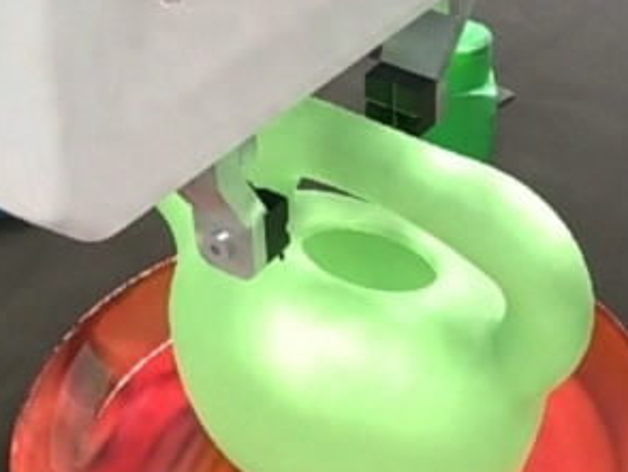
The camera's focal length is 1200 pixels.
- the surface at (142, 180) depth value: 0.226 metres
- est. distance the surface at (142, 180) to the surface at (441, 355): 0.108 metres
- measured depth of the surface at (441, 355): 0.304 metres
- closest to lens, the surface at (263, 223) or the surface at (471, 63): the surface at (263, 223)
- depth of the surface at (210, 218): 0.286 metres
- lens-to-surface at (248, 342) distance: 0.325 metres
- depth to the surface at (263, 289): 0.324 metres
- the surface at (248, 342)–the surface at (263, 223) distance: 0.053 metres
